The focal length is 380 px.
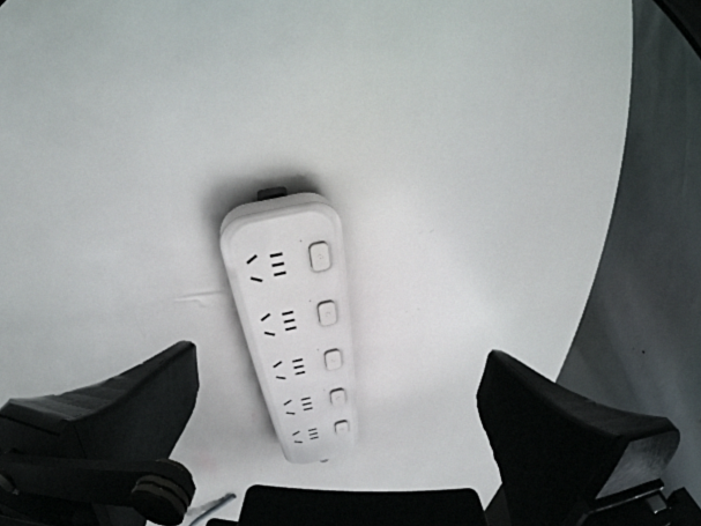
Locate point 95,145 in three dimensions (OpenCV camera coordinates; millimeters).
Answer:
(-145, -70, 177)

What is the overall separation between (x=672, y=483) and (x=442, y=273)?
0.970 metres

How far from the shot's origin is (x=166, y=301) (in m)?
0.236

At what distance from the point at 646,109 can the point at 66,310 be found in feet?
3.530

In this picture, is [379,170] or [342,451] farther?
[342,451]

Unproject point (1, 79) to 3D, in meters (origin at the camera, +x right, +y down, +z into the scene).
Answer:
(-0.199, -0.113, 0.136)

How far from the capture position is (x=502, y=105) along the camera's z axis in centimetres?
24.1

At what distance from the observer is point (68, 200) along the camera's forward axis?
18.5 cm

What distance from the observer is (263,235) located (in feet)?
0.679

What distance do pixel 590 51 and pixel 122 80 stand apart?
0.339 metres

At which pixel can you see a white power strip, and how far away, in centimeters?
(312, 419), 29.1 centimeters

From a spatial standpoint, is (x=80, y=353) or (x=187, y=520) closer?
(x=80, y=353)

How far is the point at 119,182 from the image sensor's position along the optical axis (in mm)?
192

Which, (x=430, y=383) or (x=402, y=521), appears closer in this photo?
(x=402, y=521)

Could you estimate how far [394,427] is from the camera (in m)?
0.374

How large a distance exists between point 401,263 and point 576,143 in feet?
0.612

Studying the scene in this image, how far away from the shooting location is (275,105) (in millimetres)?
201

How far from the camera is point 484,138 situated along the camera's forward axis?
9.78 inches
